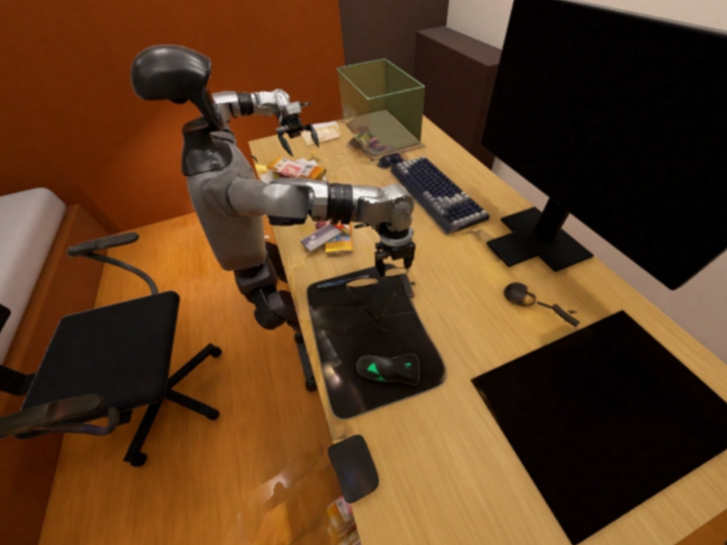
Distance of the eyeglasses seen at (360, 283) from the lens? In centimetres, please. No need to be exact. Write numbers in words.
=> sixty-four centimetres
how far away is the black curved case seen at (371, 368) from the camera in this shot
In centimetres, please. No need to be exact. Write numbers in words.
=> sixty-three centimetres
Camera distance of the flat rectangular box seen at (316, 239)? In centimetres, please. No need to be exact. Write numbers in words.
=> ninety centimetres
